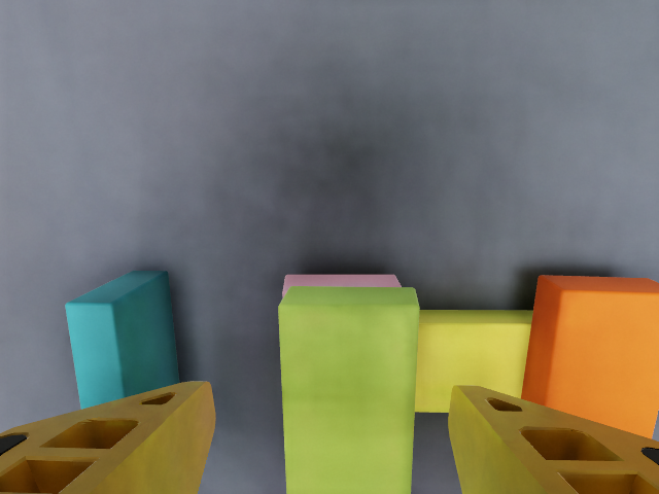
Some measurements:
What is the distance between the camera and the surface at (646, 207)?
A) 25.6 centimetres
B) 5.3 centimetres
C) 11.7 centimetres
C)

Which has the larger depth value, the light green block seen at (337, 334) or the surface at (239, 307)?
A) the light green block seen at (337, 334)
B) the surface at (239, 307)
B)

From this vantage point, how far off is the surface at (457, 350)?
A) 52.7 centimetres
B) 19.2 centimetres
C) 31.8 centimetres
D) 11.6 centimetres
D)

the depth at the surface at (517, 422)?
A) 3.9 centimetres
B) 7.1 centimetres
B)

